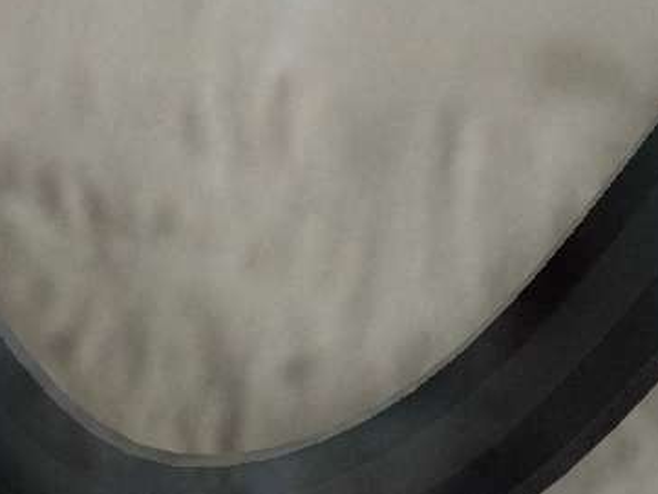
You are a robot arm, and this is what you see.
Prompt: Let me know whether the surface at (x=244, y=461) is farther from the camera than 20 centimeters.
Response: No.

Prompt: Between the surface at (x=393, y=429) and the surface at (x=244, y=461), how far is it? Answer in centimetres. A rough figure will do.
Response: Straight line: 1 centimeter.

Prompt: Along the viewing direction, how far away is the surface at (x=534, y=365)? Answer in centimetres. A rough figure will do.
Response: 8 centimeters.

Prompt: Given 6 centimeters, is the surface at (x=328, y=436) nearer the camera than that?
Response: No.

Prompt: Please determine how far apart the surface at (x=622, y=394) and the surface at (x=328, y=436) are. Answer in centimetres. A rough figure will do.
Response: Close to 2 centimeters.

Prompt: Is distance camera to the surface at (x=393, y=429) smaller than 4 centimeters?
Response: No.

Prompt: Guess how far the surface at (x=622, y=394) is from the lens. Answer in centimetres. A rough figure will do.
Response: The depth is 8 centimeters.

Prompt: how far away is the surface at (x=589, y=350) from the camera in this shot
Answer in centimetres. A rough figure will do.
Response: Looks like 8 centimeters.

